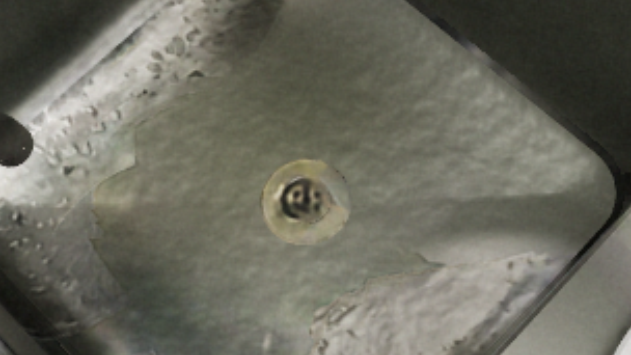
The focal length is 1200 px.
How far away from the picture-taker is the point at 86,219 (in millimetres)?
1114

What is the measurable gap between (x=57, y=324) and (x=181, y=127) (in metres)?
0.218

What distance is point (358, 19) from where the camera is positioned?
1170 millimetres

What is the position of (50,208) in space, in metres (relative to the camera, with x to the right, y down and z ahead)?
(-0.245, 0.029, 1.117)

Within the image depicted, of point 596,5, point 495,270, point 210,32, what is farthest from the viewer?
point 210,32

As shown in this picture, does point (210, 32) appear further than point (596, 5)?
Yes

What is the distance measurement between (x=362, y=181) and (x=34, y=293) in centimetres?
31.2

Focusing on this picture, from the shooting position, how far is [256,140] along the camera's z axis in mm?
1139

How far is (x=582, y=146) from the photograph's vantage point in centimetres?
109.8

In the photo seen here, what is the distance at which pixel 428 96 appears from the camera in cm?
113.8

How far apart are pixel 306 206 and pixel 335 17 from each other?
0.196m

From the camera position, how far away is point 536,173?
1.103 metres

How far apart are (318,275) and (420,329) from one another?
10.4cm

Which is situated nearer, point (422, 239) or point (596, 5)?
point (596, 5)

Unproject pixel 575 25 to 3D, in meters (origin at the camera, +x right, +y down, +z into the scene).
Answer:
(0.218, -0.127, 1.001)

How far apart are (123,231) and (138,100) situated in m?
0.130

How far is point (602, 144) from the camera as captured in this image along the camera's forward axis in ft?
3.573

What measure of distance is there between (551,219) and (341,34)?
270 millimetres

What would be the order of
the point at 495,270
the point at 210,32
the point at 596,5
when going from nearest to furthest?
1. the point at 596,5
2. the point at 495,270
3. the point at 210,32

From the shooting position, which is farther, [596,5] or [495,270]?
[495,270]

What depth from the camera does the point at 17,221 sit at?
1110mm

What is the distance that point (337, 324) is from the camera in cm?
106.7

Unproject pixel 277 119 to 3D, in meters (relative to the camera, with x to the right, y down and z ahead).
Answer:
(-0.037, -0.055, 1.146)
